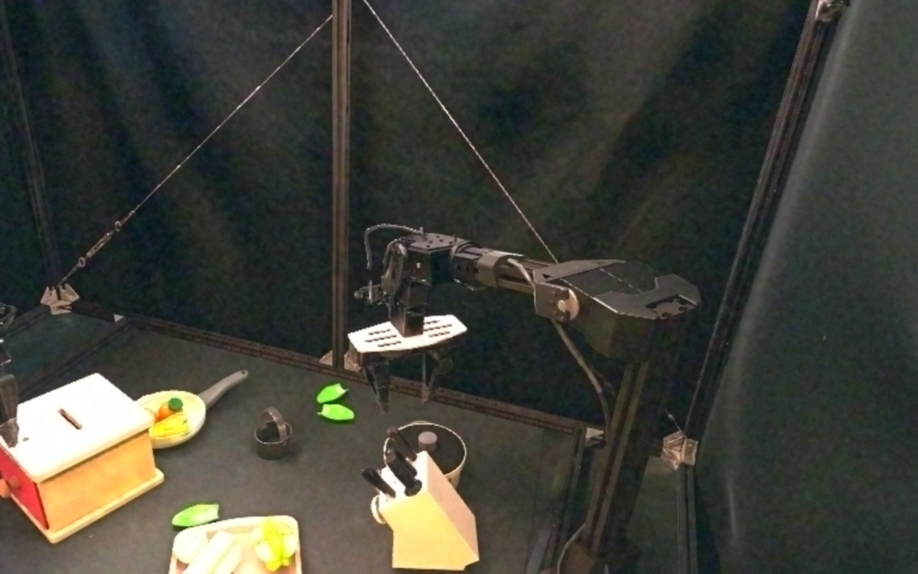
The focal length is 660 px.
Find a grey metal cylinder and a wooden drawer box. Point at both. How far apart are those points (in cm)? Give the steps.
Grey metal cylinder: pixel (281, 450), depth ≈ 97.0 cm
Wooden drawer box: pixel (75, 433), depth ≈ 82.8 cm
Difference in the image plane ≈ 22.8 cm
Depth difference = 97.0 − 82.8 = 14.2 cm
Straight-line distance = √(difference in the image plane² + depth difference²) = √(22.8² + 14.2²) = 26.9 cm
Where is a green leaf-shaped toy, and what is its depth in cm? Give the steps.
Pixel: (202, 514)
Edge pixels: (176, 515), (218, 515)
Apparent size = 218 − 176 = 42 px
Actual size ≈ 5.2 cm
Depth = focal length × actual size / apparent size = 660 × 5.2 / 42 = 81.7 cm
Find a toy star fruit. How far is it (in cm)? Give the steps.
Pixel: (276, 543)
Edge pixels: (265, 563), (293, 534)
Apparent size = √((293 − 265)² + (563 − 534)²) = 40 px
Actual size ≈ 4.7 cm
Depth = focal length × actual size / apparent size = 660 × 4.7 / 40 = 77.5 cm
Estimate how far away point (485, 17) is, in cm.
87.2
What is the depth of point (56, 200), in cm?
120.9
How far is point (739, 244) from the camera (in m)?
0.89
